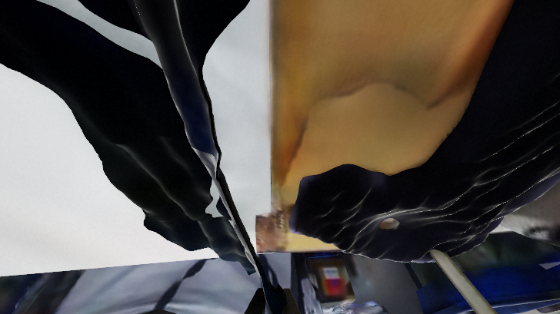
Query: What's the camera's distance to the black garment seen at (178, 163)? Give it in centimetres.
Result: That's 15.4 cm.
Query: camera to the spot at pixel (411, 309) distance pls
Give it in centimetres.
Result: That's 123.6 cm.
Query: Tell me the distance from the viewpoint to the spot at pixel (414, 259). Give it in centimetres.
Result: It's 28.7 cm away.
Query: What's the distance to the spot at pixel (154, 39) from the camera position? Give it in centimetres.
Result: Looks like 8.0 cm.
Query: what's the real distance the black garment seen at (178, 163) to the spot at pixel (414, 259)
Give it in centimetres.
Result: That's roughly 36.5 cm.
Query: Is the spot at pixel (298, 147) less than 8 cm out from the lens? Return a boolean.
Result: false
